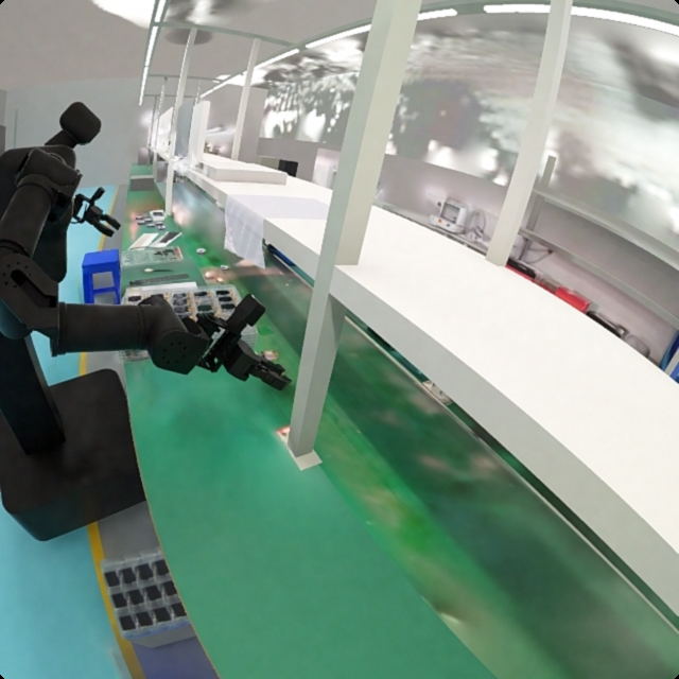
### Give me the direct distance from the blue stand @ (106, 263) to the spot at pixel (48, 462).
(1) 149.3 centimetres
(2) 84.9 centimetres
(1) 149.3 centimetres

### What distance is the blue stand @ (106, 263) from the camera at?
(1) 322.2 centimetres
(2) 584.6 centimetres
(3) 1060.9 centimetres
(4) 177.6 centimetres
(4) 177.6 centimetres

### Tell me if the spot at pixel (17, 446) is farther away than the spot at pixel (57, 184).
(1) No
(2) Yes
(2) Yes

